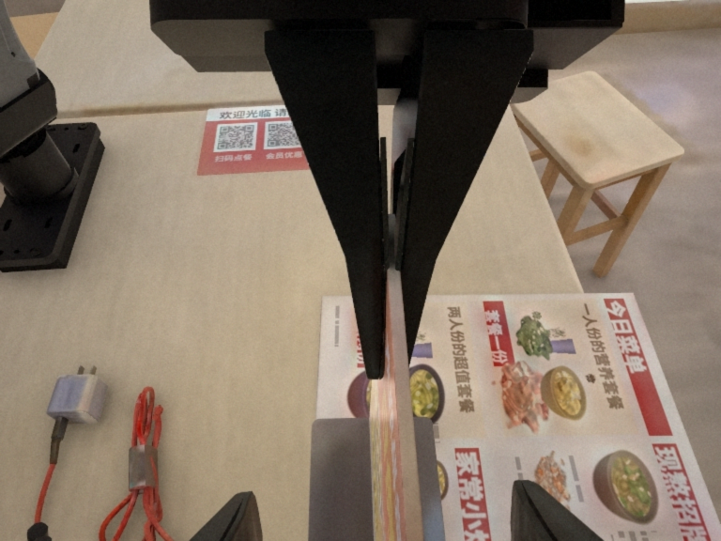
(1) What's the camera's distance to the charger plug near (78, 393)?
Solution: 15.7 in
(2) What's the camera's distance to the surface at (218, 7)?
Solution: 3.5 in
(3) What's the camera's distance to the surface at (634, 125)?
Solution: 42.7 in
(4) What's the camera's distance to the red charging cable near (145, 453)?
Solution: 14.8 in
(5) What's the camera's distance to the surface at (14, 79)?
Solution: 15.8 in
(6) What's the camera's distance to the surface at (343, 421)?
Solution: 9.6 in
